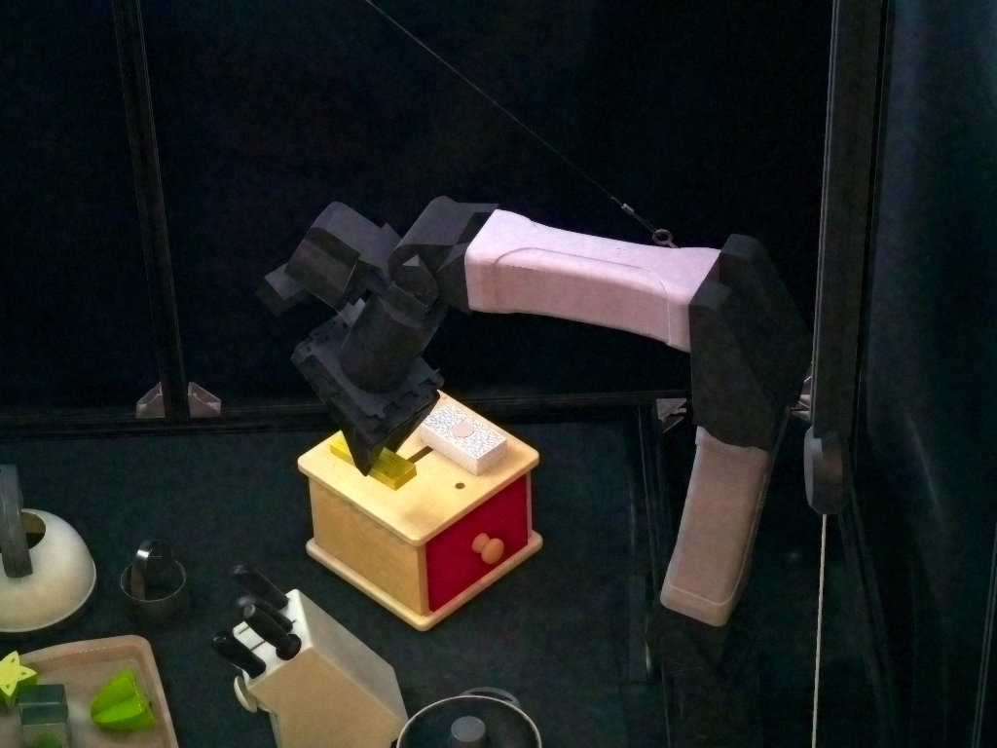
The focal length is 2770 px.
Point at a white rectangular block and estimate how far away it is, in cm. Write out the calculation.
Location: (458, 430)
Endpoints: (451, 460), (476, 419)
Apparent span = sqrt((476 - 451)^2 + (460 - 419)^2) = 48 px
Real span ≈ 4.2 cm
Depth = focal length * real span / apparent span = 2770 * 4.2 / 48 = 242.4 cm
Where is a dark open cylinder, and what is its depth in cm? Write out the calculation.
Location: (165, 574)
Endpoints: (147, 537), (159, 629)
Apparent span = sqrt((159 - 147)^2 + (629 - 537)^2) = 93 px
Real span ≈ 8.2 cm
Depth = focal length * real span / apparent span = 2770 * 8.2 / 93 = 244.2 cm
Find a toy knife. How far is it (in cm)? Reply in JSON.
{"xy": [223, 648], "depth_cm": 214.9}
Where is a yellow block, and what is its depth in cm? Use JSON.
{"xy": [394, 476], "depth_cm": 223.1}
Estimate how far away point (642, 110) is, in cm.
238.4
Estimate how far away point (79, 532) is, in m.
2.476
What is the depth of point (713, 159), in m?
2.419
